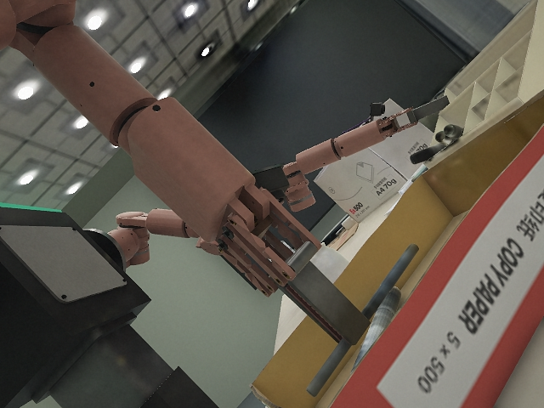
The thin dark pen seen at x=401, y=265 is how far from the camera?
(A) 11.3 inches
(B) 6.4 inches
(A)
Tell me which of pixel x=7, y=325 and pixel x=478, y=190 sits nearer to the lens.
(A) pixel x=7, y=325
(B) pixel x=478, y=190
(B)
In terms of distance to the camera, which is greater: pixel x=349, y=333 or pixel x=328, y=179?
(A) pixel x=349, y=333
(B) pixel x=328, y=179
(B)
